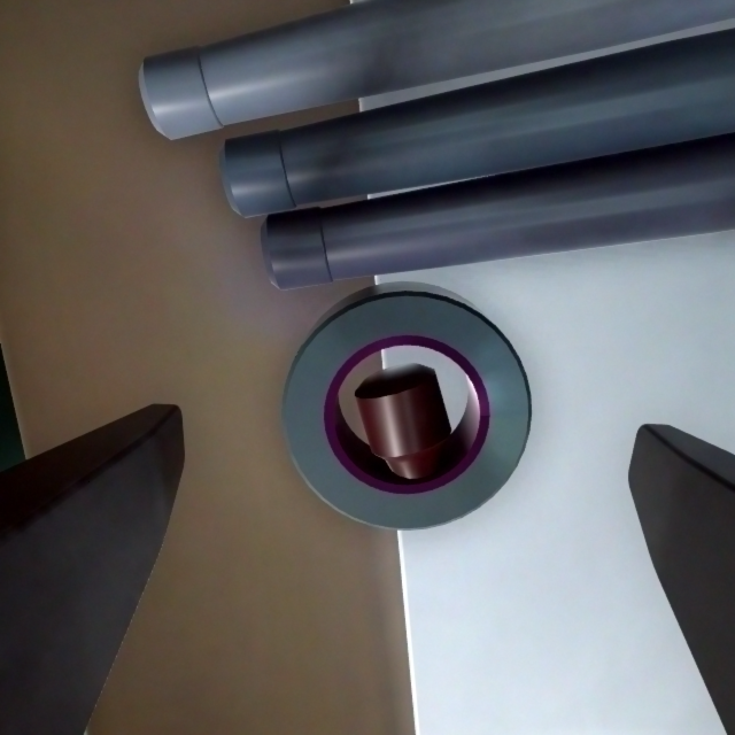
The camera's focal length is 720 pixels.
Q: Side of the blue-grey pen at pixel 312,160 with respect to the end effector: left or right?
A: left
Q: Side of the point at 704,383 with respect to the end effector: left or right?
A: right
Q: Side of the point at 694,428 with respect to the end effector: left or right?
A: right
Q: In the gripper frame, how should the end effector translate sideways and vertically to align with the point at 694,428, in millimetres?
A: 59 right and 13 down
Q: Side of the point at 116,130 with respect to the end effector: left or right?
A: left
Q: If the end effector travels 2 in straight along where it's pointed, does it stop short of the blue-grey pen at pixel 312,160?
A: No
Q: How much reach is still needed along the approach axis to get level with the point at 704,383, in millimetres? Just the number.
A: 33
